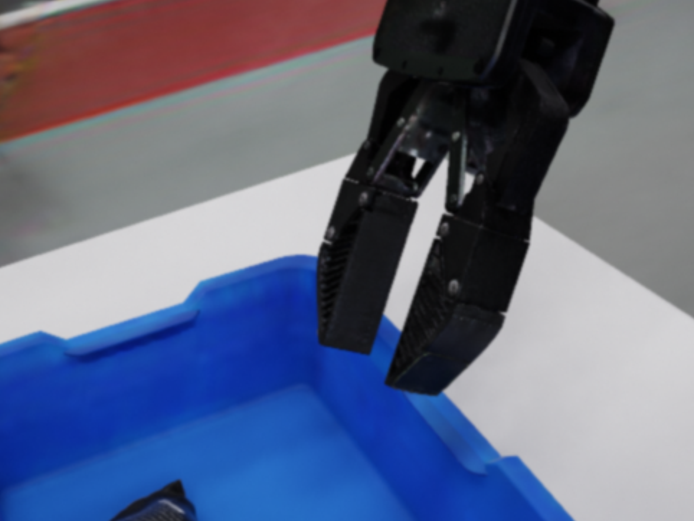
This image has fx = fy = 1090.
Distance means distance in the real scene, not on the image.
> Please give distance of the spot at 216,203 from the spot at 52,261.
133 millimetres.
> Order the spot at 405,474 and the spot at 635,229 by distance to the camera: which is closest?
The spot at 405,474.
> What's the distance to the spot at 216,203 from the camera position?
839 millimetres.
